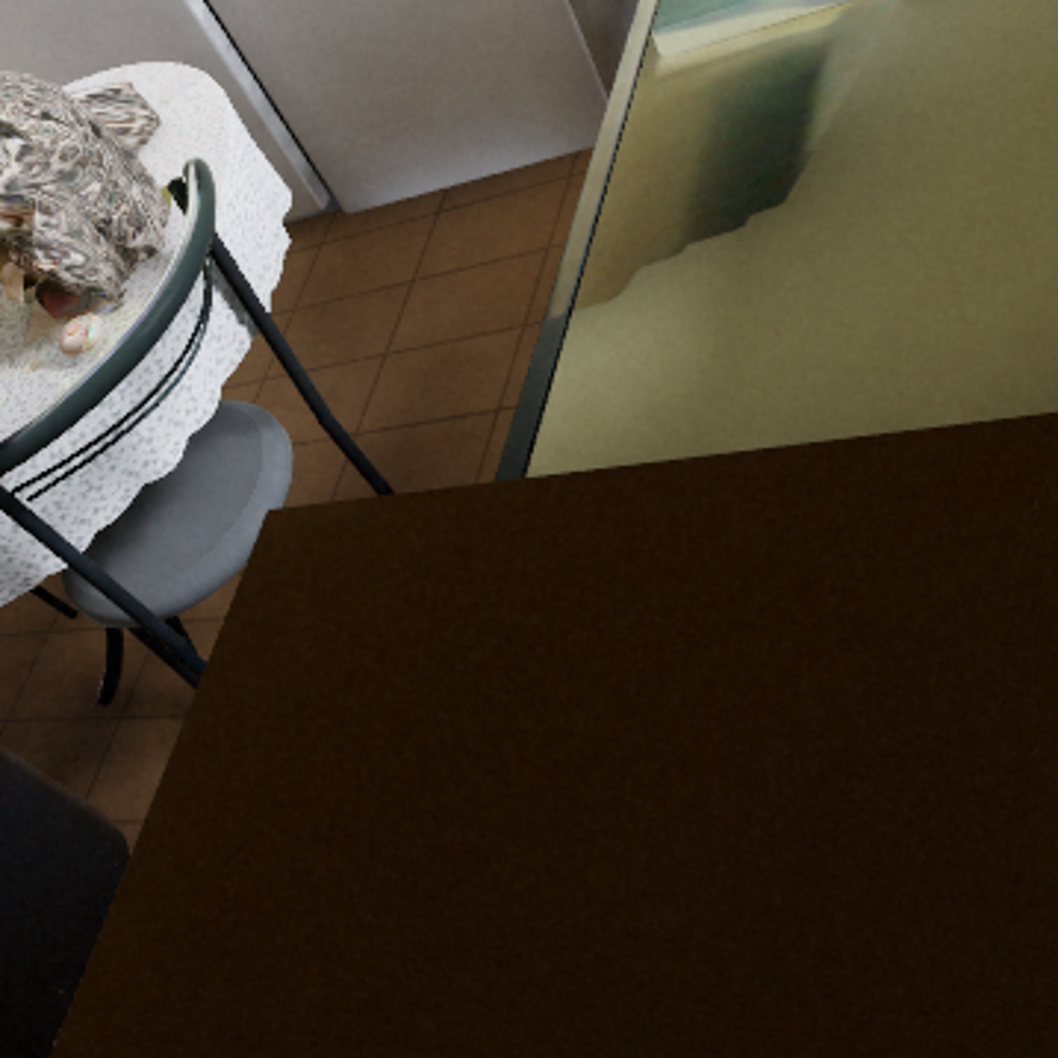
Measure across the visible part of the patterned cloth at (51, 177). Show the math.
True size ≈ 22.1 cm
Edge pixels: (44, 279), (59, 88)
Apparent size = √((59 - 44)² + (279 - 88)²) = 192 px
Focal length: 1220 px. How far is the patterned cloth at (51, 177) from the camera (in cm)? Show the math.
Distance = focal length · true size / apparent size = 1220 · 22.1 / 192 = 140.4 cm
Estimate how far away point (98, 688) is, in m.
2.318
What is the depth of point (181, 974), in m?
0.716
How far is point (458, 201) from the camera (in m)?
2.610
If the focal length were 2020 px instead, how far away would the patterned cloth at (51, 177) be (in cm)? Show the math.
Distance = focal length · true size / apparent size = 2020 · 22.1 / 192 = 232.5 cm
